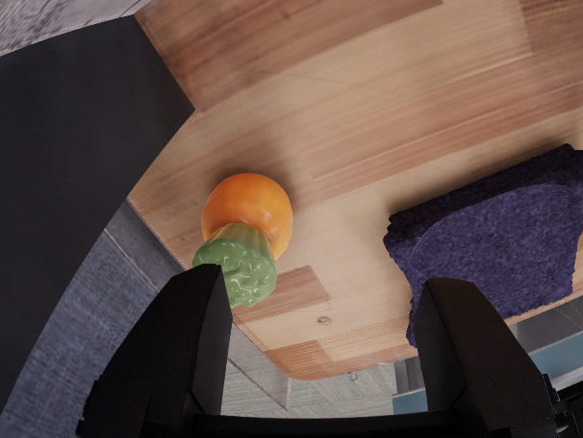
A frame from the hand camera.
**Assess if the purple cloth seen at (544, 203) is at a larger distance from the camera than point (247, 390). Answer in JSON.**
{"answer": false}

**Estimate the distance that separates point (535, 230) and the purple cloth seen at (544, 203). Give it in millimeters. Answer in JSON.**
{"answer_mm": 15}

**How far is point (455, 333) from where the picture was taken? Give it in millimeters. Answer in JSON.**
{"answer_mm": 68}

**Which one is more in the foreground, point (508, 264) or point (221, 377)? Answer in JSON.**
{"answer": "point (221, 377)"}

